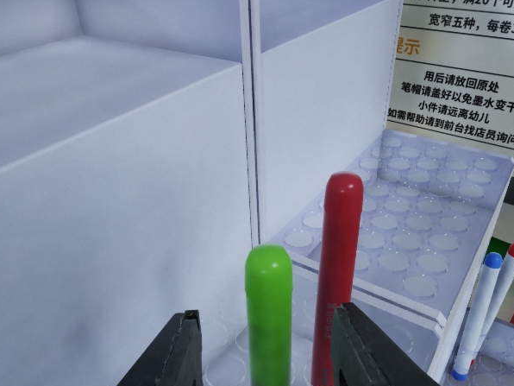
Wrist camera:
I need to move sideways to line up with the blue capped marker @ (x=474, y=317), and the move is 14.1 cm to the right.
From the hand's current position, the surface at (x=473, y=37) is to the right.
Along the gripper's pointing direction, the blue capped marker @ (x=474, y=317) lies ahead of the fingertips by 13.4 cm.
